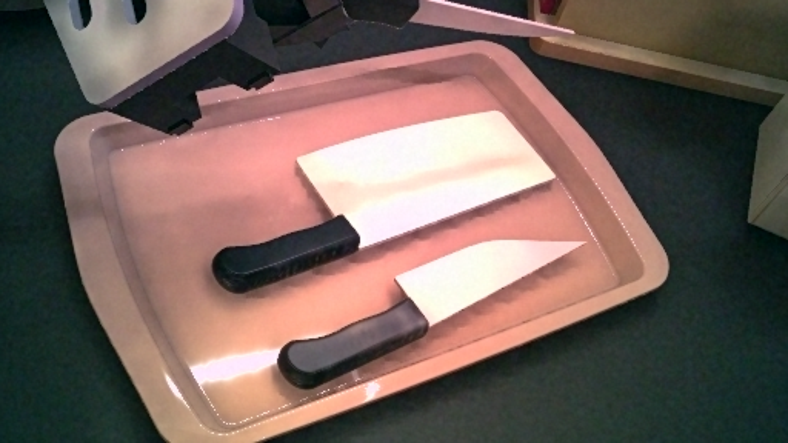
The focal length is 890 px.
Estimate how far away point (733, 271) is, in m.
0.391
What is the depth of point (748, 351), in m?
0.366
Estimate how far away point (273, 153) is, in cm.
37.0
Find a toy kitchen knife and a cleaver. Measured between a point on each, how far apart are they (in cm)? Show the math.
Toy kitchen knife: pixel (445, 279), depth ≈ 33.9 cm
Cleaver: pixel (388, 185), depth ≈ 36.6 cm
Offset across the image ≈ 4.3 cm
Depth offset = 36.6 - 33.9 = 2.7 cm
Distance = sqrt(offset across the image^2 + depth offset^2) = sqrt(4.3^2 + 2.7^2) = 5.1 cm
